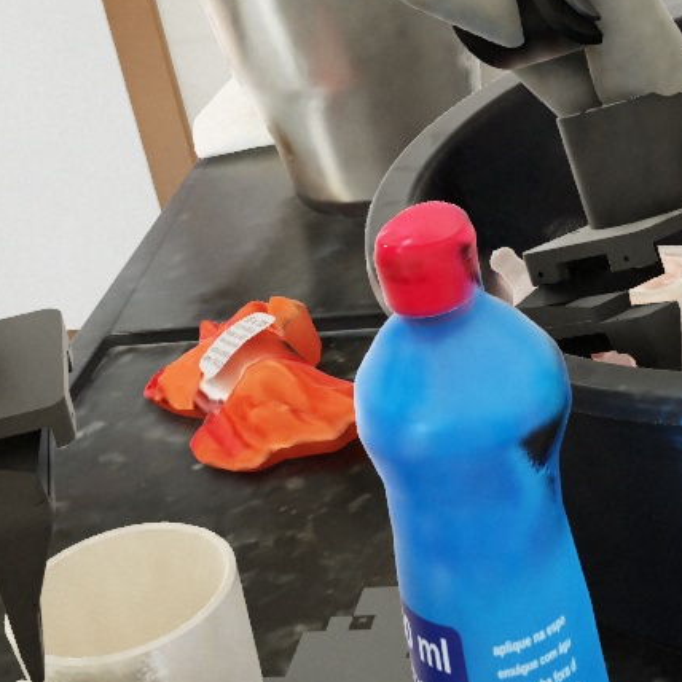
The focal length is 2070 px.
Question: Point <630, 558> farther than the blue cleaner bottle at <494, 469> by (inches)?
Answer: 7.0 in

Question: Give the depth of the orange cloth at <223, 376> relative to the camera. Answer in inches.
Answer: 41.7 in

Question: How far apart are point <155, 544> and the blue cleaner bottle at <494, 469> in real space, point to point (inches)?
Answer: 8.8 in

